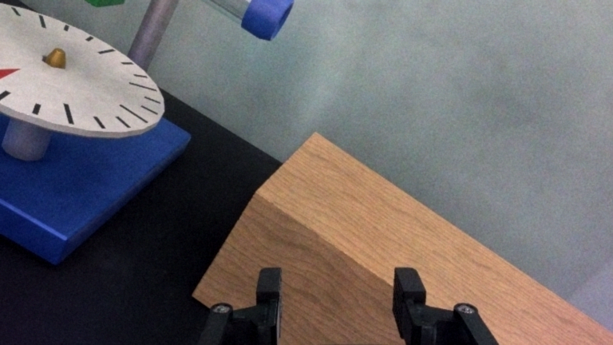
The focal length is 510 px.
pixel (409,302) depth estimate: 169 mm
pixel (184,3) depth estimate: 456 mm
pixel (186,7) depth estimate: 457 mm
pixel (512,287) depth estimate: 324 mm
